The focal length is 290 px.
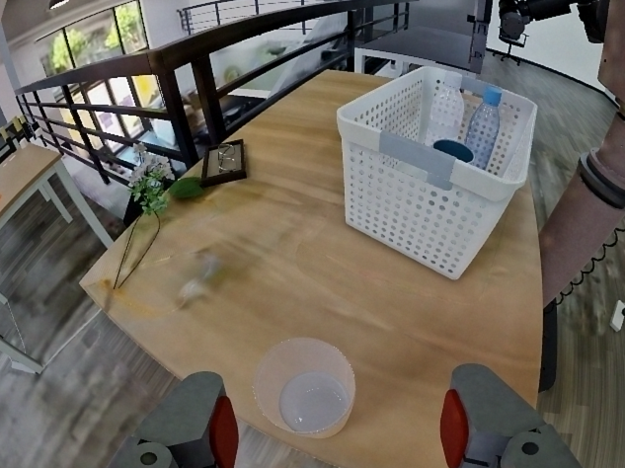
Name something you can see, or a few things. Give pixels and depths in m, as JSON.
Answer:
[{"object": "clear plastic cup", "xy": [287, 376], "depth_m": 0.251}, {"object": "dark brown shallow tray", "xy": [208, 179], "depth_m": 0.591}, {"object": "white plastic basket", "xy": [474, 209], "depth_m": 0.301}]

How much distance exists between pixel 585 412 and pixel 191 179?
5.634ft

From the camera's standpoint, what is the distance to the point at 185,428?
0.266 ft

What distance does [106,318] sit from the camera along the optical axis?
3.909ft

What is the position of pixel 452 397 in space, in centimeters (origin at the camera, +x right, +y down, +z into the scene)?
(5.4, 6.6, 9.3)

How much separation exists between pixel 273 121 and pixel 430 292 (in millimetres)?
639

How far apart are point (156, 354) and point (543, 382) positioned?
105.7cm

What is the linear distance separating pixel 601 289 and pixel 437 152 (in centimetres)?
172.6

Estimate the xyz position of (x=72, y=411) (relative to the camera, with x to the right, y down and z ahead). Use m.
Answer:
(-1.137, 0.845, 0.849)

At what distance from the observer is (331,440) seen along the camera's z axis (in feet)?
0.926

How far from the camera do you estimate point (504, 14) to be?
0.524 meters

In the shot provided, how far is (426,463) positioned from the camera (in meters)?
0.247

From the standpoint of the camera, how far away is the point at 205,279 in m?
0.448

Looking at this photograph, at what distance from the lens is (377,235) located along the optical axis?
46.7 centimetres

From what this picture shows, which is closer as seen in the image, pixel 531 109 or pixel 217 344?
pixel 217 344

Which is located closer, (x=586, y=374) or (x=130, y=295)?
(x=130, y=295)

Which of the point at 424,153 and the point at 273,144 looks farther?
the point at 273,144

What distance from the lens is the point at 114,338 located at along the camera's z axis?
1122mm
